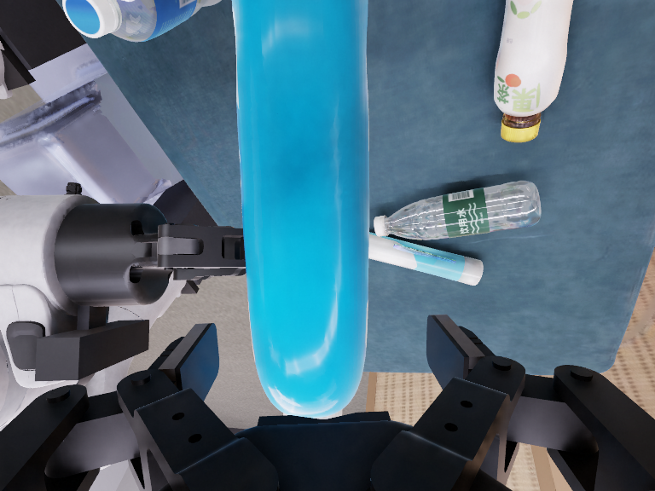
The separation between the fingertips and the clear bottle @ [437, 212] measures 39.8 cm.
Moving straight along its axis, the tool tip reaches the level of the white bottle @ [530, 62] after 22.9 cm.
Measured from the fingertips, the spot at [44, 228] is 19.4 cm away.
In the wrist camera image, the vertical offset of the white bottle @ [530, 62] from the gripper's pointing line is 17.4 cm up.
